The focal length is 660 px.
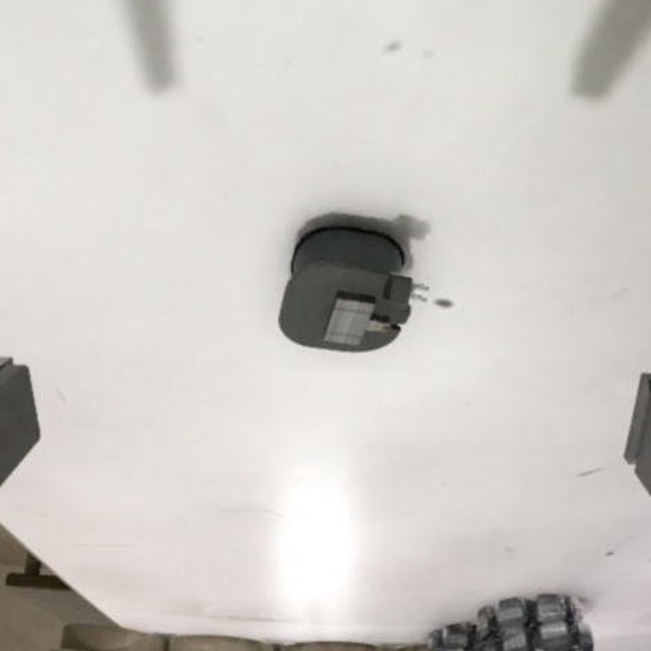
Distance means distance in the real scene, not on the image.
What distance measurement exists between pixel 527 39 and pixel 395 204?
56mm

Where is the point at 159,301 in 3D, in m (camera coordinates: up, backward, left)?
(0.008, -0.198, 0.050)

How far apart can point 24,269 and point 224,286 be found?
0.201 ft

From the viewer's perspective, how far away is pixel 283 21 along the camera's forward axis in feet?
0.421

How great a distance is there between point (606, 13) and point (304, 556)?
0.337 m

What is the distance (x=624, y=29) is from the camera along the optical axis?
124mm

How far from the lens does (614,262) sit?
18.1 cm

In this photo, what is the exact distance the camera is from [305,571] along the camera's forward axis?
0.404 metres

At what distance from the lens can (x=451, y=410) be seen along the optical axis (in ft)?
0.807

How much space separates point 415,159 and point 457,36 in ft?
0.113

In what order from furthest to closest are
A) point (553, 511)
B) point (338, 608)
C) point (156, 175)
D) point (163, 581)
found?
point (338, 608) → point (163, 581) → point (553, 511) → point (156, 175)

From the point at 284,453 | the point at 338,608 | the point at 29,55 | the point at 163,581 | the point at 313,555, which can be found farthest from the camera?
the point at 338,608

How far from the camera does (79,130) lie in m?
0.148

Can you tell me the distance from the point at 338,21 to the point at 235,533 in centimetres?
28.9

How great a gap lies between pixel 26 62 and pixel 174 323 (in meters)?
0.097

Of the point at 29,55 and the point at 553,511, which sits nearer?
the point at 29,55

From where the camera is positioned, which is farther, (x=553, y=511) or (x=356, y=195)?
(x=553, y=511)

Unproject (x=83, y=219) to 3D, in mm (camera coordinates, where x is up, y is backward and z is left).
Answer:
(30, -171, 65)

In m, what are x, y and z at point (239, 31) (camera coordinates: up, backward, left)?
(0.062, -0.130, 0.018)

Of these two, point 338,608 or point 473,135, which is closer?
point 473,135

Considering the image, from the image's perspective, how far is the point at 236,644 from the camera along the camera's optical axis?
57.0 cm

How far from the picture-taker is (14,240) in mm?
176

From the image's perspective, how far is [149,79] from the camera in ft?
0.454
